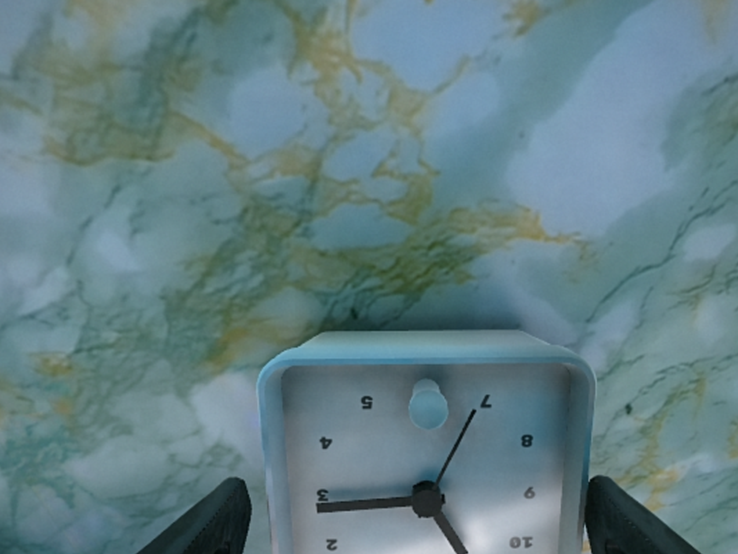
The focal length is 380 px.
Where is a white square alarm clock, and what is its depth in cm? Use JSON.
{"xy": [396, 513], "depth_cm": 10.4}
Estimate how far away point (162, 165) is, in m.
0.120
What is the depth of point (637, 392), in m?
0.136
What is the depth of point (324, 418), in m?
0.098
